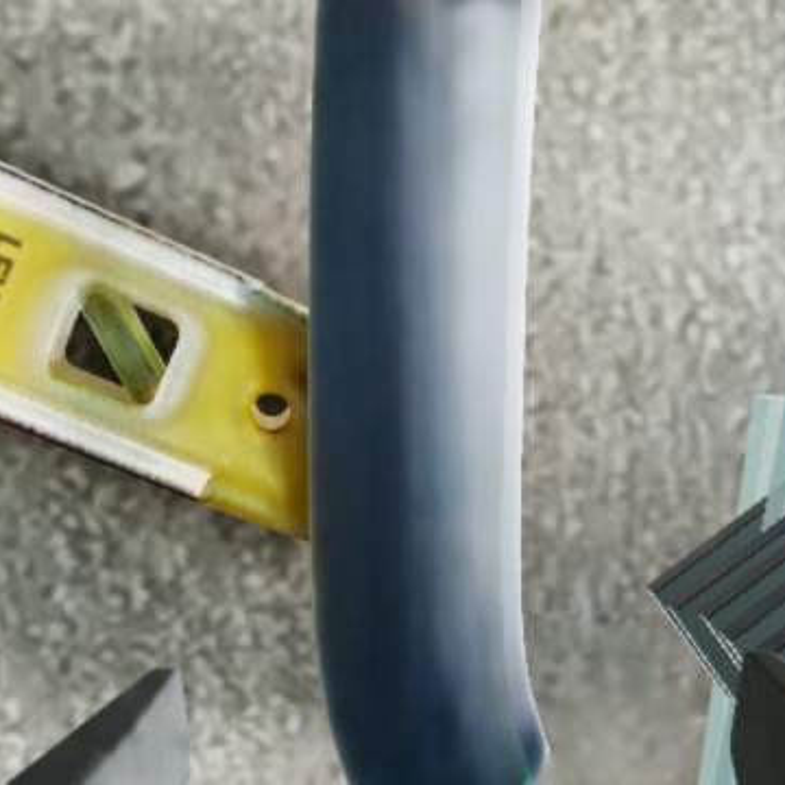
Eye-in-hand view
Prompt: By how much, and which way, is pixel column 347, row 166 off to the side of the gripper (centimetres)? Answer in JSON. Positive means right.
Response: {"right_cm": -1.7}

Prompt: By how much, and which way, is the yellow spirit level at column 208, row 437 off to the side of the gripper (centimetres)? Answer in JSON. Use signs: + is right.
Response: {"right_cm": -4.6}

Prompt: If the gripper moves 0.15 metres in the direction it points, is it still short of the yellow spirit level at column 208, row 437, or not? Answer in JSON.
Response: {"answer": false}

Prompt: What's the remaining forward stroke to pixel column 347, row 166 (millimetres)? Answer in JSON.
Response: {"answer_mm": 80}

